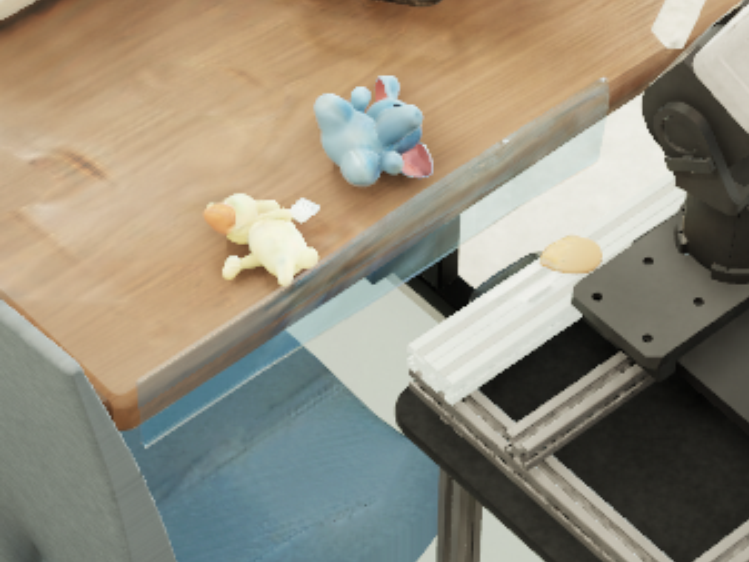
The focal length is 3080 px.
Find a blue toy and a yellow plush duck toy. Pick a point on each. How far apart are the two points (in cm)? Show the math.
Blue toy: at (350, 134), depth ≈ 178.9 cm
Yellow plush duck toy: at (285, 254), depth ≈ 173.4 cm
Gap in the image plane ≈ 7.4 cm
Depth gap = 178.9 - 173.4 = 5.5 cm
Distance = √(gap in the image plane² + depth gap²) = √(7.4² + 5.5²) = 9.2 cm
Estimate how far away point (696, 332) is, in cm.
169.6
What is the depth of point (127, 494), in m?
1.62
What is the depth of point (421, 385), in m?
1.72
